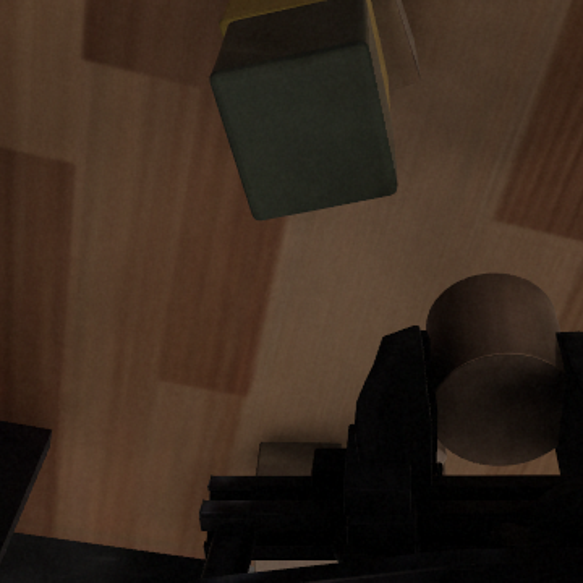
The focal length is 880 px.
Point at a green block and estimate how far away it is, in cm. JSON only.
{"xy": [321, 85], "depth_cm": 14.2}
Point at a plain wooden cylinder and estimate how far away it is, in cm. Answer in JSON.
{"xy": [483, 358], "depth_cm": 16.0}
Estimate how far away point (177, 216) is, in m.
0.251
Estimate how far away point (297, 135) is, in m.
0.147
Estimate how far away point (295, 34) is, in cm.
14.9
